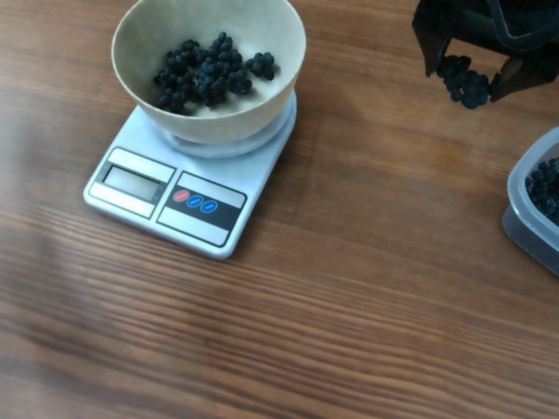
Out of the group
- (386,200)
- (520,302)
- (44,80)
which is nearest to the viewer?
(520,302)

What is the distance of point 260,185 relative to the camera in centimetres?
47.6

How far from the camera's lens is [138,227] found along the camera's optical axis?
0.47m

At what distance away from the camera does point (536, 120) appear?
1.751 feet

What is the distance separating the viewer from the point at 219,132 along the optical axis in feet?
1.42

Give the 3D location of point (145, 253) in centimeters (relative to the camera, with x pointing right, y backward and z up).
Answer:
(-12.3, -47.0, -4.0)

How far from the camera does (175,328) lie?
1.440 feet

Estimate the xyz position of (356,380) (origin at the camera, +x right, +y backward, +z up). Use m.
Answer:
(0.062, -0.419, -0.139)

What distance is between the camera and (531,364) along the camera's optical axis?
1.388ft

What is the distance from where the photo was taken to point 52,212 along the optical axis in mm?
490

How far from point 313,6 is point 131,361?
1.449 ft

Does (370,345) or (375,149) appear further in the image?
(375,149)

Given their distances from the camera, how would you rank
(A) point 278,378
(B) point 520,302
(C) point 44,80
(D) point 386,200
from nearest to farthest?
(A) point 278,378
(B) point 520,302
(D) point 386,200
(C) point 44,80

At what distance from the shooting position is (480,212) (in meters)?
0.49

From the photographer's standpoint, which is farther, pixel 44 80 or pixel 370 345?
pixel 44 80

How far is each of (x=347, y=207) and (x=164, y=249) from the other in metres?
0.17

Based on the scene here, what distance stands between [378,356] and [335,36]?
359mm

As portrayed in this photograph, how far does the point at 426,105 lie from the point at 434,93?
0.77 inches

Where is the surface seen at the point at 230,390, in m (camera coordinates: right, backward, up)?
(-0.040, -0.416, -0.147)

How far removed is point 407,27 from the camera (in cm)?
59.5

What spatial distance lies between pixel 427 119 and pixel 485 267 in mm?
166

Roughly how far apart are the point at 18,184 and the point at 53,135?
62 mm
